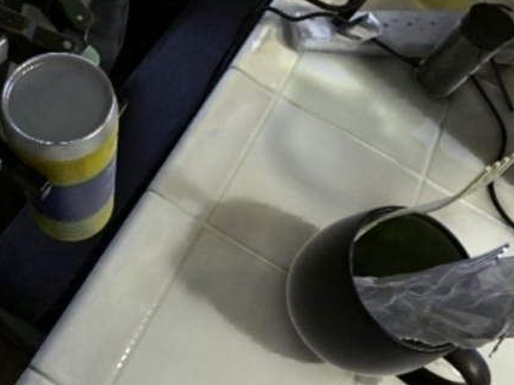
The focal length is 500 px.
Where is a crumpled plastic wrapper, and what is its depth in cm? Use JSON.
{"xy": [432, 305], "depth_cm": 26.4}
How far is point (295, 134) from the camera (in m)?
0.458
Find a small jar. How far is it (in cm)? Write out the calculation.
Position in the image: (445, 68)
Edge pixels: (436, 45), (469, 76)
Size in the image = sqrt((469 - 436)^2 + (76 - 45)^2) = 45 px
Physical size ≈ 4.3 cm
Depth = focal length * physical size / size in the image = 500 * 4.3 / 45 = 47.8 cm
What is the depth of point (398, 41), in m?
0.505
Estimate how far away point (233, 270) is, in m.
0.390
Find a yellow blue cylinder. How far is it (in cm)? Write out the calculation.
Position in the image: (65, 108)
Edge pixels: (23, 161), (118, 127)
Size in the image = sqrt((118 - 23)^2 + (161 - 127)^2) = 101 px
Physical size ≈ 4.8 cm
Depth = focal length * physical size / size in the image = 500 * 4.8 / 101 = 23.8 cm
